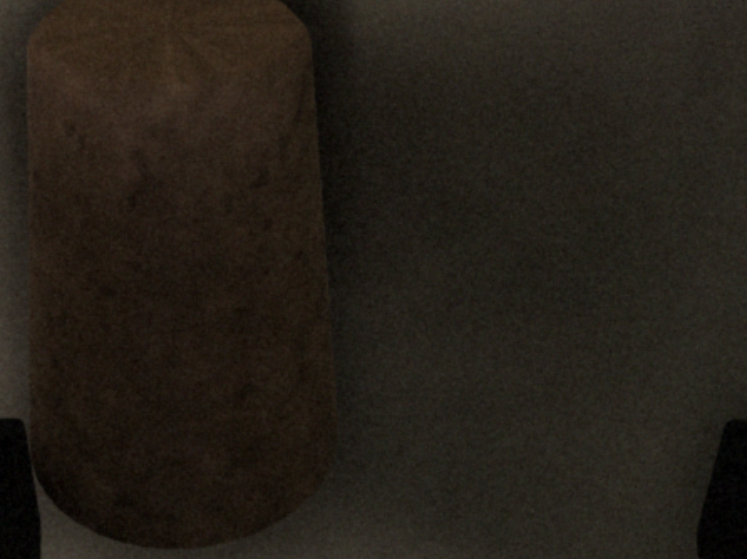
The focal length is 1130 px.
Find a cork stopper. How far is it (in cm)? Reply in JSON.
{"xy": [171, 273], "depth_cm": 6.5}
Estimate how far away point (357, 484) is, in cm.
10.6
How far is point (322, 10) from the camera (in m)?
0.07
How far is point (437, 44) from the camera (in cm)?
7.7
